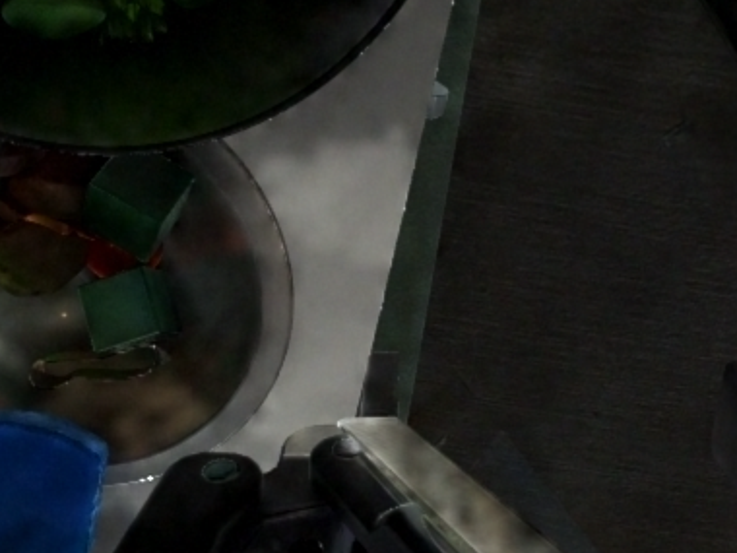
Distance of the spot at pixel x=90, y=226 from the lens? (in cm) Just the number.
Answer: 32.1
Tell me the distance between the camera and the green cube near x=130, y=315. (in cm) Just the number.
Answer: 33.4
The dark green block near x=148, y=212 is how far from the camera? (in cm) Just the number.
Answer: 30.6
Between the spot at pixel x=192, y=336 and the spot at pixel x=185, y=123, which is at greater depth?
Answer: spot at pixel x=192, y=336
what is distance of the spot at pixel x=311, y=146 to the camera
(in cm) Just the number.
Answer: 27.9
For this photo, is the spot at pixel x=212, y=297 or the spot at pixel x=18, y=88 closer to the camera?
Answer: spot at pixel x=18, y=88
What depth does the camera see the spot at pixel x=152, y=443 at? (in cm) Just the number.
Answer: 32.4
